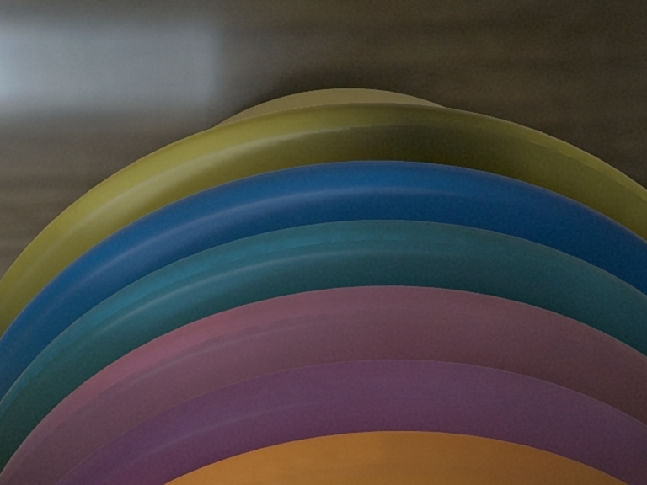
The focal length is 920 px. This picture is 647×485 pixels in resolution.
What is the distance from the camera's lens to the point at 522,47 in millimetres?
121

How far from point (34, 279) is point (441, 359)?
0.04 m

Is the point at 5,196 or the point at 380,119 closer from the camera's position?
the point at 380,119

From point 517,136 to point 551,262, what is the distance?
0.01 meters

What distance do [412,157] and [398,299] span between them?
0.061ft

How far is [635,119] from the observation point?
0.13 metres

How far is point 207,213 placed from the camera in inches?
2.85

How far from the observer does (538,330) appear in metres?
0.07

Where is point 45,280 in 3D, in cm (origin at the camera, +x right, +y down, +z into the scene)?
(-2.5, 0.3, 8.3)

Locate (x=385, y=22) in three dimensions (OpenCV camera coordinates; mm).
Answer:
(8, -29, 120)

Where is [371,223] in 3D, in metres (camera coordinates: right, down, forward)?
(0.004, -0.001, 0.069)

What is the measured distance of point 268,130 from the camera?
77mm

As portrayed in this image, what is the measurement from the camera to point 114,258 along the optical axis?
7.4 cm

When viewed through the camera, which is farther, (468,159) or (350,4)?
(350,4)

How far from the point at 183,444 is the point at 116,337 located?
0.01 m

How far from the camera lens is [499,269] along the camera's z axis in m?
0.07

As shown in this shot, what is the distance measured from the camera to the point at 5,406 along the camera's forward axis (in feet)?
0.24

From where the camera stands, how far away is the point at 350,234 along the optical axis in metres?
0.07

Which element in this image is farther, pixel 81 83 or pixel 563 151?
pixel 81 83

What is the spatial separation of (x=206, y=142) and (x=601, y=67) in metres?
0.07
